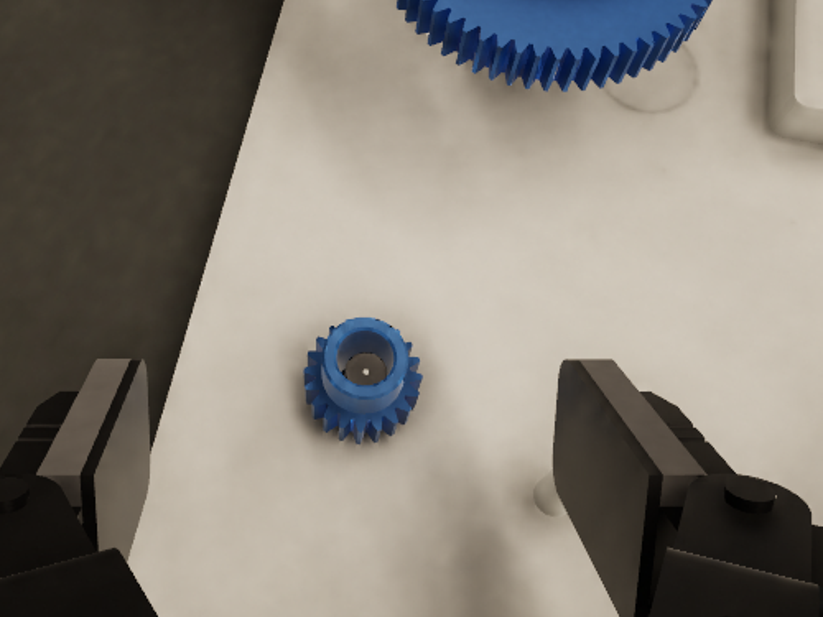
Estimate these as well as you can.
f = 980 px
gripper translation to the point at (315, 525) ... Left: 0.005 metres, down: 0.035 metres, forward: 0.026 metres.
the small blue gear at (331, 359) sideways distance from gripper ... Left: 0.002 metres.
the point at (542, 354) offset left or right of the fingertips ... Right: 0.041 metres.
the small blue gear at (331, 359) distance along gripper axis ... 0.027 metres.
